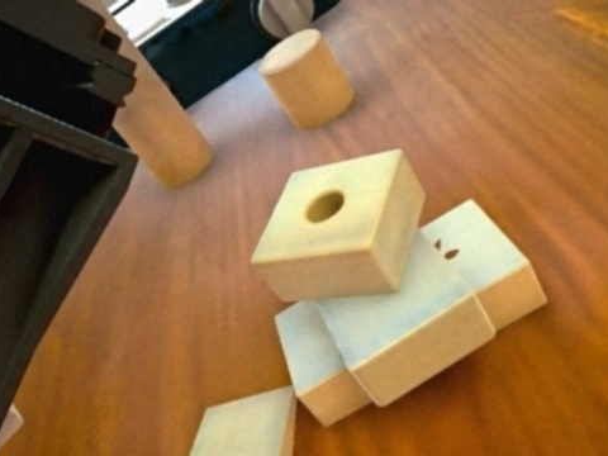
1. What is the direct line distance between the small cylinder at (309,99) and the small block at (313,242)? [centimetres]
From the small cylinder at (309,99) to the small block at (313,242) it is 13.6 centimeters.
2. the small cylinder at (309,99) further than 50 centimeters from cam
No
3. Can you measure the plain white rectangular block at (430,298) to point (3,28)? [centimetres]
The straight-line distance between the plain white rectangular block at (430,298) and point (3,28) is 12.3 centimeters.
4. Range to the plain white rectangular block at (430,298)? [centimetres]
The plain white rectangular block at (430,298) is at a depth of 12.6 centimeters.
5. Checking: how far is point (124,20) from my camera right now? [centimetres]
Looking through the camera, point (124,20) is about 42.9 centimeters away.
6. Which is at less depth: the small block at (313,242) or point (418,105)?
When the small block at (313,242) and point (418,105) are compared by distance to the camera, the closer is the small block at (313,242).
